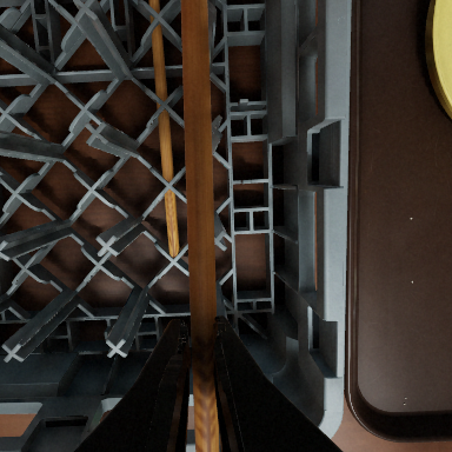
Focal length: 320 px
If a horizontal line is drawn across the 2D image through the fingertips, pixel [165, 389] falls below it.
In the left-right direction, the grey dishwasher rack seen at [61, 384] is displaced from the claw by 91 mm to the left.
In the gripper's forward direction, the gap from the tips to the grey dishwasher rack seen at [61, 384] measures 68 mm.
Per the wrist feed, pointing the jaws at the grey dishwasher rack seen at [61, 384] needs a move down.
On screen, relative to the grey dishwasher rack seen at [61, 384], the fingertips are higher.
